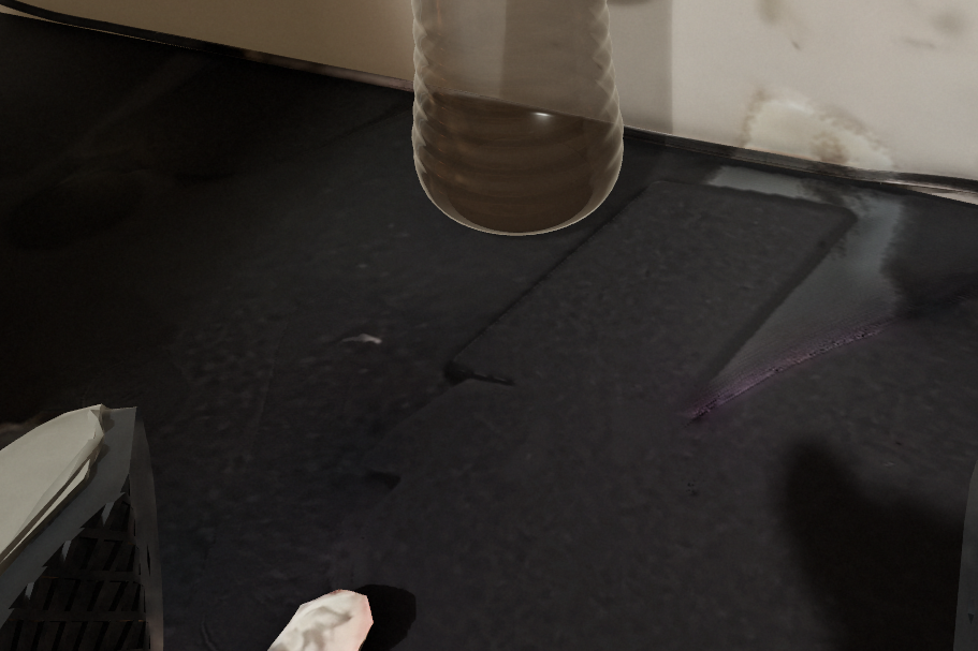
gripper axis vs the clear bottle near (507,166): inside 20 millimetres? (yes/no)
No.

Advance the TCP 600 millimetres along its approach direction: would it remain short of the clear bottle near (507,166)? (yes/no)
No.

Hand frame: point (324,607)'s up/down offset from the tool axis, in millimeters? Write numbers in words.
Down: one hundred twenty-eight millimetres.

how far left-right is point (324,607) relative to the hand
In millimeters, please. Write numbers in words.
Left: fifty millimetres.

